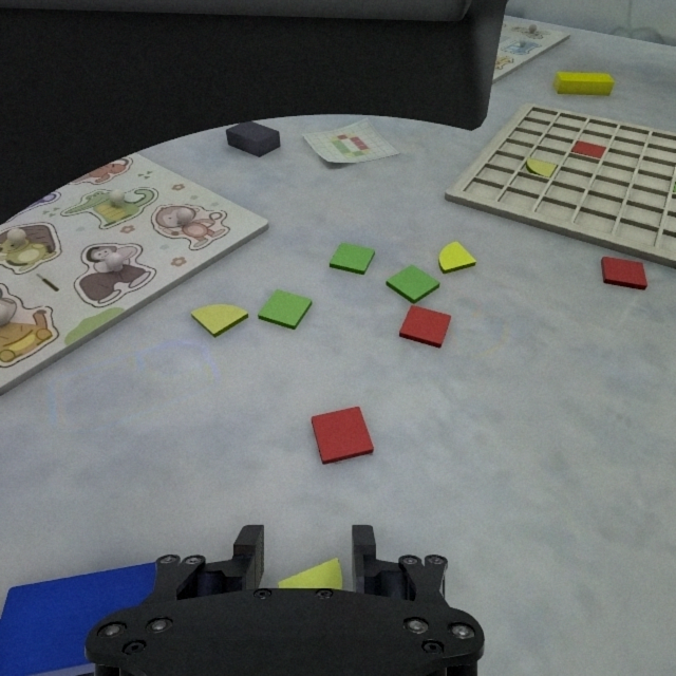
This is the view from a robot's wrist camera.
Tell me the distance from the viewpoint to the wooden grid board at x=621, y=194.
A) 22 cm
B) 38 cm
B
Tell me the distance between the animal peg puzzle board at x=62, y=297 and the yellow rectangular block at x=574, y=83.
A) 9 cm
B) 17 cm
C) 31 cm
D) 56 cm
D
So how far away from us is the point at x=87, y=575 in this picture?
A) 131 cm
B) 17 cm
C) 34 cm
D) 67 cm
B
